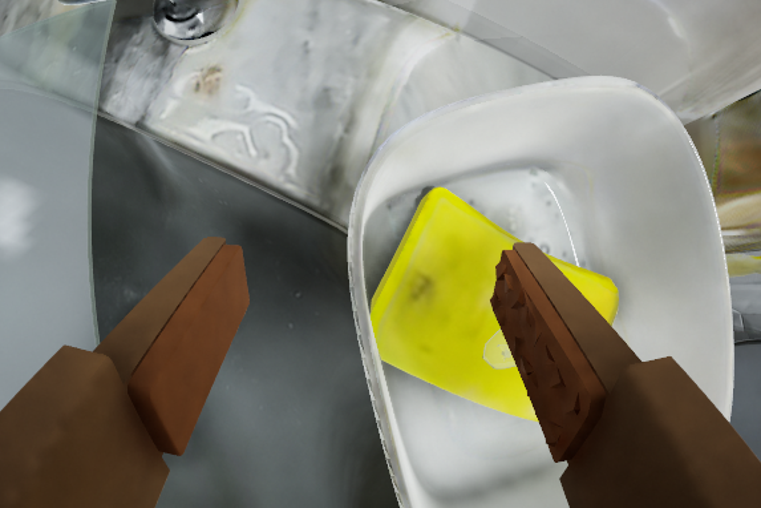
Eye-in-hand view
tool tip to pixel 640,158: 13.3 cm
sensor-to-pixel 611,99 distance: 11.9 cm
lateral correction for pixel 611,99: right
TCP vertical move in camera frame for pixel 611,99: up
